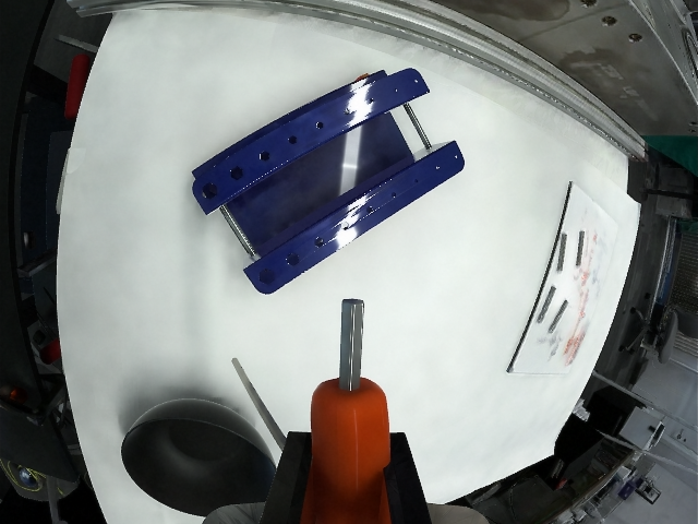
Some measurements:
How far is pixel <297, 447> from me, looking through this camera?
Roughly 65mm.
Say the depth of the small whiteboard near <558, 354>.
Roughly 448mm.
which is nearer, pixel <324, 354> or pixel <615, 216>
Pixel <324, 354>.
